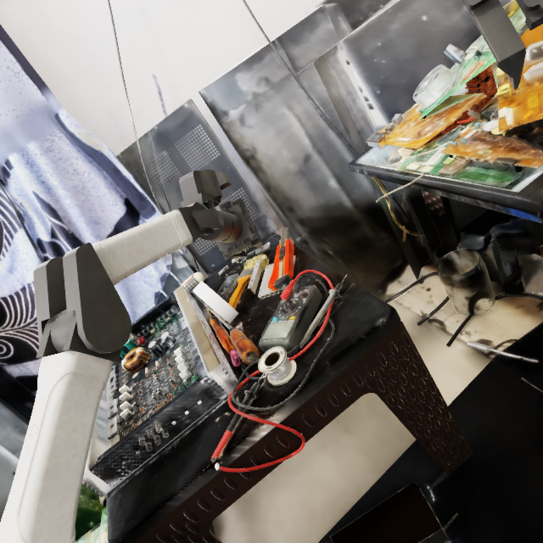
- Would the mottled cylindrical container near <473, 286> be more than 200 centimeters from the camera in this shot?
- No.
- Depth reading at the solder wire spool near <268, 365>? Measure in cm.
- Its depth is about 57.4 centimeters.
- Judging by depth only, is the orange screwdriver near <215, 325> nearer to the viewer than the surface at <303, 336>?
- No.
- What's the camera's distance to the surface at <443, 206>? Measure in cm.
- It's about 96.7 centimeters away.
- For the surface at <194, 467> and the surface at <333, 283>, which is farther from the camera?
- The surface at <333, 283>, it's more distant.
